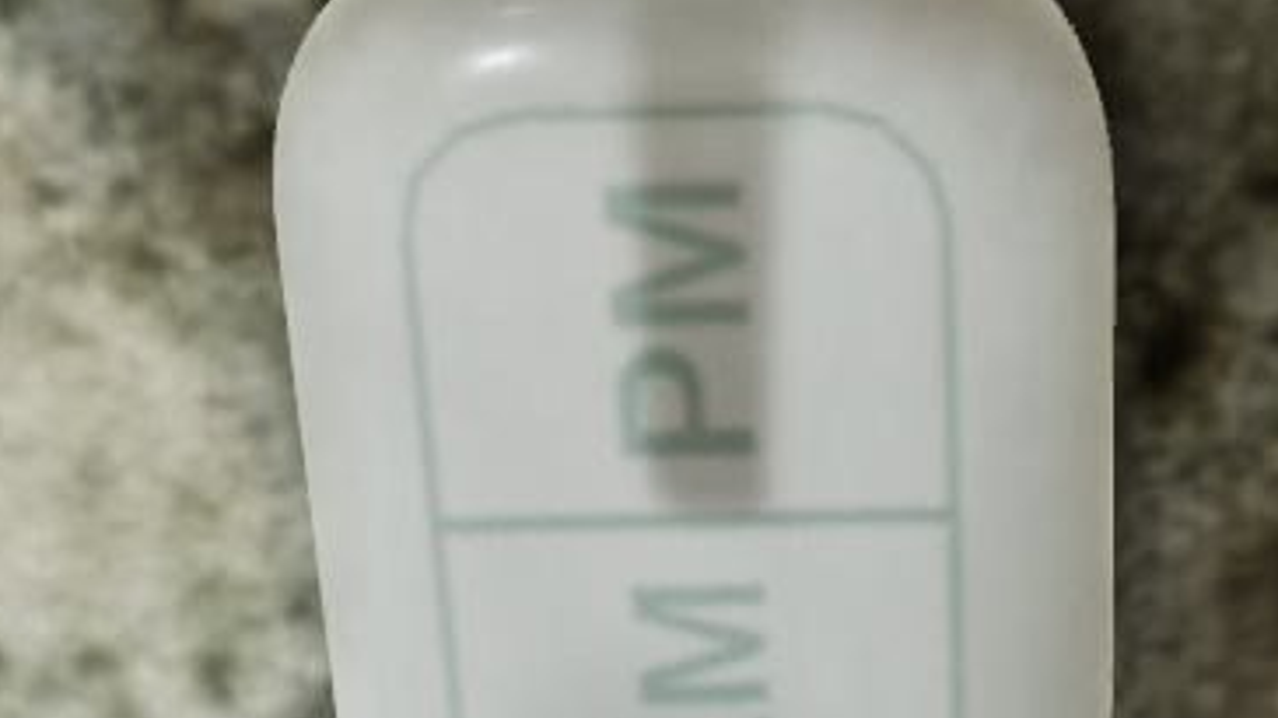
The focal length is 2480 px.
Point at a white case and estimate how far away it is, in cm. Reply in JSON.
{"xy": [828, 394], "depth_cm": 12.6}
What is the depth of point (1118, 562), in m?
0.15
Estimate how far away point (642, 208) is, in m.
0.12
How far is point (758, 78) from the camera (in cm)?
12.1
